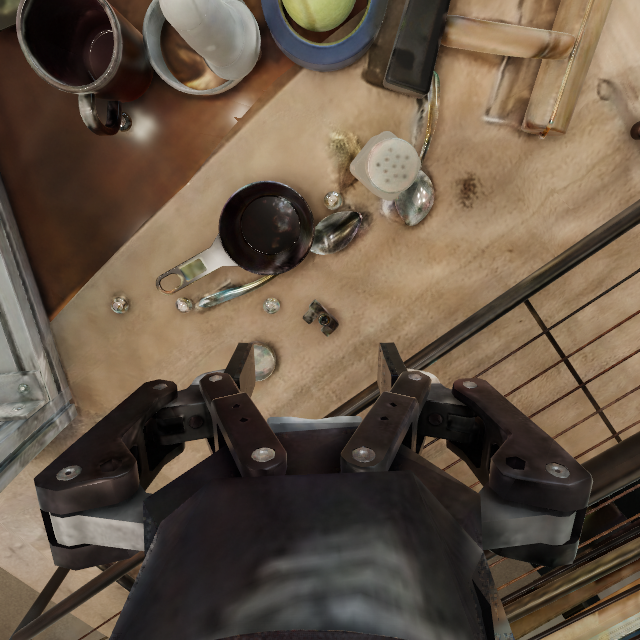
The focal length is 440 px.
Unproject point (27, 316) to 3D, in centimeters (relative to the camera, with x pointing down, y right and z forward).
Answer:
(-0.4, -30.4, 45.3)

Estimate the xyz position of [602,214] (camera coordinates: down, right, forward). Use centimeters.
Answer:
(-10.9, 29.1, 44.9)

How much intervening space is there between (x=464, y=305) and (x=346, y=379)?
157 millimetres

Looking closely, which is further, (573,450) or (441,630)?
(573,450)

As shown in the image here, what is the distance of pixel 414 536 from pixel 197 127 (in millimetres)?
440

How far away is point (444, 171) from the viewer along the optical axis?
43.5cm

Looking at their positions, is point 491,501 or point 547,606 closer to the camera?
point 491,501

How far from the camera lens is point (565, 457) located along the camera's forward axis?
0.116 metres

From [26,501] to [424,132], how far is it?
652mm

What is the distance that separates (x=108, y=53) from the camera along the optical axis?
0.399 meters

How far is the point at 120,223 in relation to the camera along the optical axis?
454 mm

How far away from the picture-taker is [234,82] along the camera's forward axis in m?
0.394

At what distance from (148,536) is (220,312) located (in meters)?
0.395

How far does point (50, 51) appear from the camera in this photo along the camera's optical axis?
1.163ft

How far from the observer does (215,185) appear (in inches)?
17.32

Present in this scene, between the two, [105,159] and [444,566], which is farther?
[105,159]

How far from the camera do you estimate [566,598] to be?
57.5 cm

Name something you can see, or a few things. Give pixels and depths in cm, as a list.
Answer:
- whitish rounded cylinder (230, 58): 35.7 cm
- blue ring (354, 50): 37.7 cm
- dark wire rack (605, 474): 16.9 cm
- dark mug (63, 59): 37.0 cm
- black rectangular block (404, 59): 37.1 cm
- dark measuring scoop (279, 221): 44.5 cm
